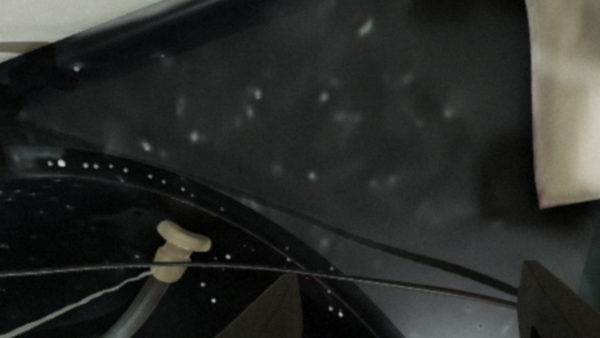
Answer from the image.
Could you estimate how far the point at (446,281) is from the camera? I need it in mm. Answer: Maybe 285 mm.
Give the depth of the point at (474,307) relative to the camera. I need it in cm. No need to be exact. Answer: The camera is 28 cm from the point at (474,307).
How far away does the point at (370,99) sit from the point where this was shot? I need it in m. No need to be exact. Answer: The point at (370,99) sits about 0.29 m away.
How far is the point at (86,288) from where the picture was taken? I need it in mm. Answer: That's 541 mm.
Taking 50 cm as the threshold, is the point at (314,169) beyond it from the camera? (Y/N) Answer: N
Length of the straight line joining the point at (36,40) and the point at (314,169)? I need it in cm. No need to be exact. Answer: Around 13 cm, point to point.
